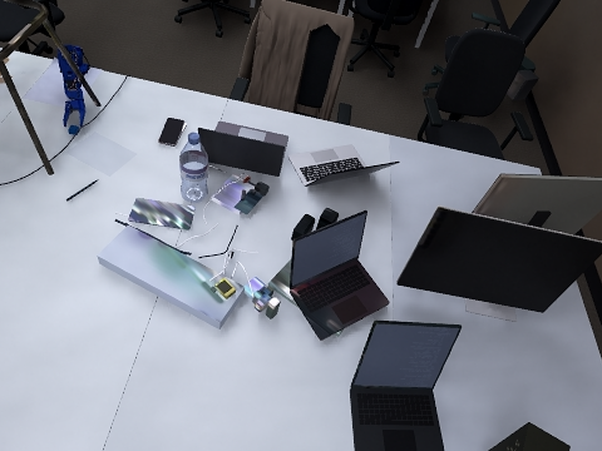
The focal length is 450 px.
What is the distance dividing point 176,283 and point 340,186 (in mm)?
822

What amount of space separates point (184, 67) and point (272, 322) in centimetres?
261.4

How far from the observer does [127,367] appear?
1.323 metres

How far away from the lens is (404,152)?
2146 mm

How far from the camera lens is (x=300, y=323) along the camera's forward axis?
1.503m

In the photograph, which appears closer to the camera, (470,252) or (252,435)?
(252,435)

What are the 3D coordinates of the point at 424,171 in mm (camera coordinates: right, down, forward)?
(578, -255, 2089)

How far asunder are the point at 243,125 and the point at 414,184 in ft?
2.684

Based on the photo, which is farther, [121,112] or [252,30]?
[252,30]

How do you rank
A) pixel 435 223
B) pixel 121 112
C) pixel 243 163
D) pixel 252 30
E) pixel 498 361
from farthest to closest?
pixel 252 30
pixel 121 112
pixel 243 163
pixel 498 361
pixel 435 223

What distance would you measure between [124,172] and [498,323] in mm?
1528

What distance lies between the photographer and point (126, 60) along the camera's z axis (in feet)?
11.067

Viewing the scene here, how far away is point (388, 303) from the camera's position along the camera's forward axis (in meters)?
1.568

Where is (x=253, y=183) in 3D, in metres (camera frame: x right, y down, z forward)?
(-0.192, -0.172, 1.850)

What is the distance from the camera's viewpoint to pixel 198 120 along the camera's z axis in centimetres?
202.1

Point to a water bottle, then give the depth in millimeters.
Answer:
(196, 172), 1596 millimeters

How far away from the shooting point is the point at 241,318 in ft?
4.847

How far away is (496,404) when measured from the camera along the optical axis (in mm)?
1448
